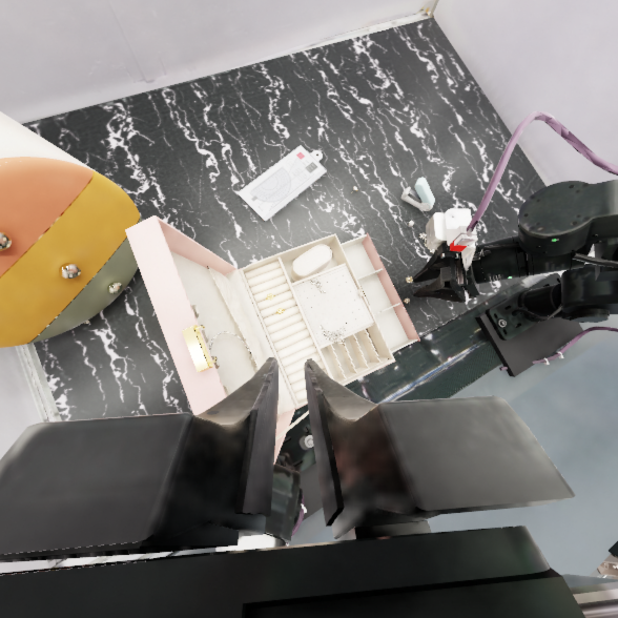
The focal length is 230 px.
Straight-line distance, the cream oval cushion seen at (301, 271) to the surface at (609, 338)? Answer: 70.4 cm
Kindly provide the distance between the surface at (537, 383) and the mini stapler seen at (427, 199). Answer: 43.7 cm
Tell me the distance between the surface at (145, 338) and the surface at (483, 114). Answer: 92.2 cm
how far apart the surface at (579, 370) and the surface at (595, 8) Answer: 67.1 cm
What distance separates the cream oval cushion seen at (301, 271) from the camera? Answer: 36.3 cm
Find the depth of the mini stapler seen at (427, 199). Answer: 48.6 cm
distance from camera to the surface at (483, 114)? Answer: 59.7 cm
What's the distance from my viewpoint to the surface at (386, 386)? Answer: 43.9 cm
